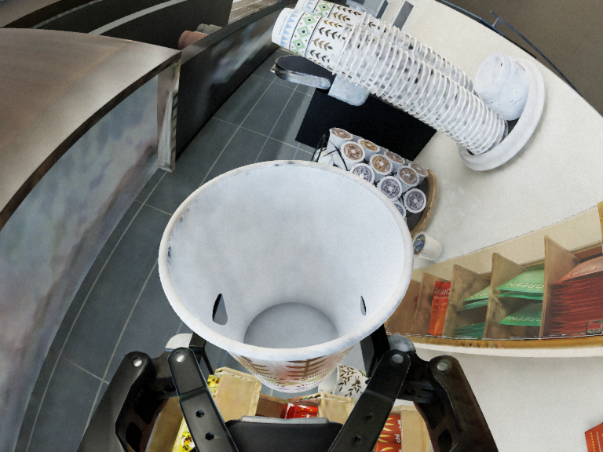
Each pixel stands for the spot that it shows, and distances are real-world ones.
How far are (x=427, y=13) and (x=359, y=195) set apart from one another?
4.681 ft

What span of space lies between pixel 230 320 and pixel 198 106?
0.752 meters

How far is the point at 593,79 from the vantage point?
788 millimetres

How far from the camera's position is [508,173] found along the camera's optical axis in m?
0.379

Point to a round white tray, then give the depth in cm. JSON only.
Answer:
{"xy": [513, 143], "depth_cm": 35.5}

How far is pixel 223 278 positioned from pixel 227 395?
23.7 centimetres

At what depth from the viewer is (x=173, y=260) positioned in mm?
97

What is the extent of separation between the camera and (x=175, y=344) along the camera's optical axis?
0.112m

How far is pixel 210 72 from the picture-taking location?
708 millimetres

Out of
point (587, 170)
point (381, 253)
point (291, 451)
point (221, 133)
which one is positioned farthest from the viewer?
point (221, 133)

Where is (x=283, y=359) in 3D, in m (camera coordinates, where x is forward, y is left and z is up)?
(0.068, 0.004, -0.034)

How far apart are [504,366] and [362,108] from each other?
630mm

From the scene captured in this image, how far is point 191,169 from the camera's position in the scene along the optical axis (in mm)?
742

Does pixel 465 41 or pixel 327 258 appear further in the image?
pixel 465 41

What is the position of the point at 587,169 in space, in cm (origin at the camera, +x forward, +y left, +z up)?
(22.5, -34.4, 6.7)

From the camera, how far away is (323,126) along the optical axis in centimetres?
75.0

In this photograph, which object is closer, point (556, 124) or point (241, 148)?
point (556, 124)

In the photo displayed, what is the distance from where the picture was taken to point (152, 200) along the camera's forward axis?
0.648 m
